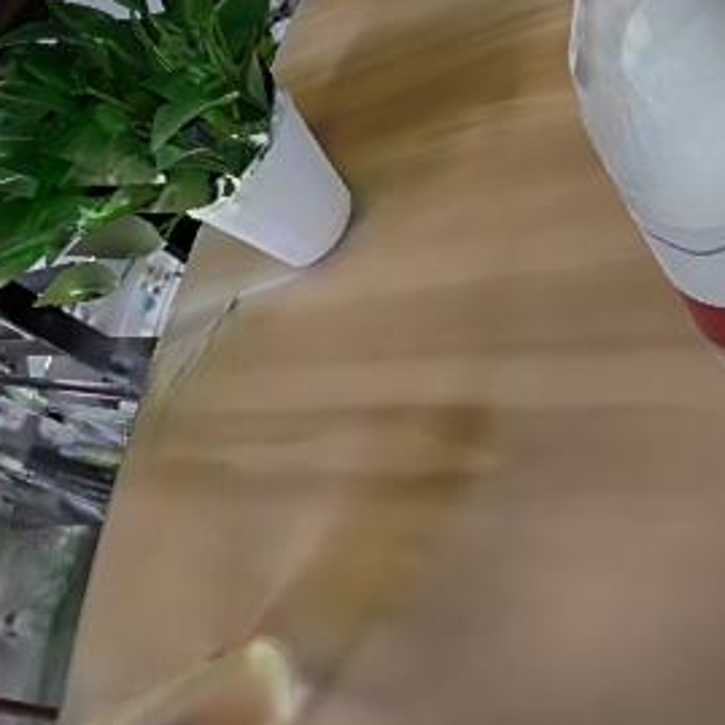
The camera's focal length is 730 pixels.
How far is the water bottle near (712,214) from me, looking through this camera?
18.0 cm
How far is the potted plant near (171,125) from me, looking through this camera?
32.5 cm
How far is the point at (92,216) from me, looking through this camera?
35.7 cm
How far is the point at (95,138) from me, looking through this camera?
33.3 cm
